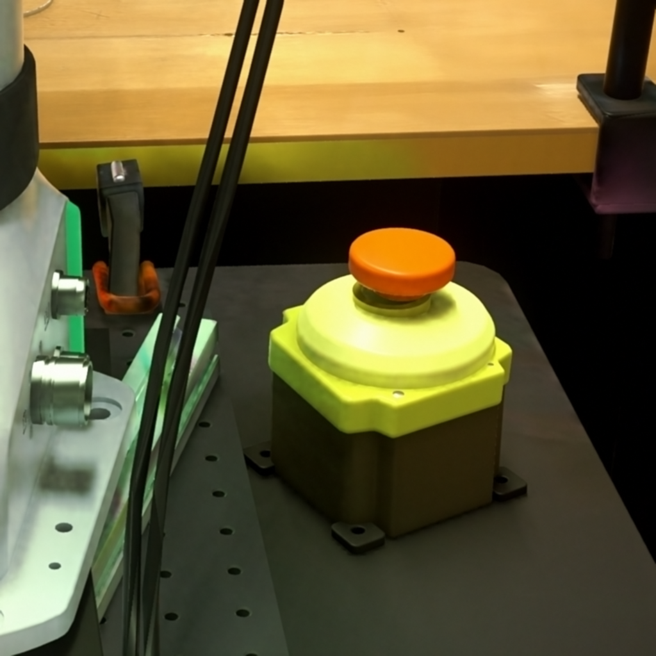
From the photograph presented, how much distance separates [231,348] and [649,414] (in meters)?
0.43

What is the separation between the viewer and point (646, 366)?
1.28 m

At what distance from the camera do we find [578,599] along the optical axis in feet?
2.58

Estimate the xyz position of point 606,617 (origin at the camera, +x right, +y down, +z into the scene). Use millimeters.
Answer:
(102, 106, 776)

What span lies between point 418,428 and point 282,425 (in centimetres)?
6.5

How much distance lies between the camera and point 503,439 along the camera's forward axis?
0.88 meters

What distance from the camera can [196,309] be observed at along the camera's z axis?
67.3 cm

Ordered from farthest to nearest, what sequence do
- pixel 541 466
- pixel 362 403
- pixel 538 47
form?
pixel 538 47
pixel 541 466
pixel 362 403

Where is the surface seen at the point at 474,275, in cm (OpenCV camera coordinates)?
(7.0, -2.5, 100.8)

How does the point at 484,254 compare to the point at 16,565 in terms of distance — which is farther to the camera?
the point at 484,254

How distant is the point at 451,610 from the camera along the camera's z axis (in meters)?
0.78

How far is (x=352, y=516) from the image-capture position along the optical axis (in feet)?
2.65

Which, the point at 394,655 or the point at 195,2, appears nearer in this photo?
the point at 394,655

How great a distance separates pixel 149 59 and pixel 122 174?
0.23 metres

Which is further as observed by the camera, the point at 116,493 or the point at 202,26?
the point at 202,26

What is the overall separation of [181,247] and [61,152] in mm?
429

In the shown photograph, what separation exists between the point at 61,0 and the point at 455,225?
0.56 m

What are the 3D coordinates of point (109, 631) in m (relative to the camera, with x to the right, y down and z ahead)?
(-0.076, 0.105, 0.733)

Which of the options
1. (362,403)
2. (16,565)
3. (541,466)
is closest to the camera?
(16,565)

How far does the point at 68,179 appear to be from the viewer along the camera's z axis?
3.593ft

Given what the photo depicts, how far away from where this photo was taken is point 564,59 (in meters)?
1.22

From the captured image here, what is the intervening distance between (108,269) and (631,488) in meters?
0.48

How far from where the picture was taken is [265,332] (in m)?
0.95
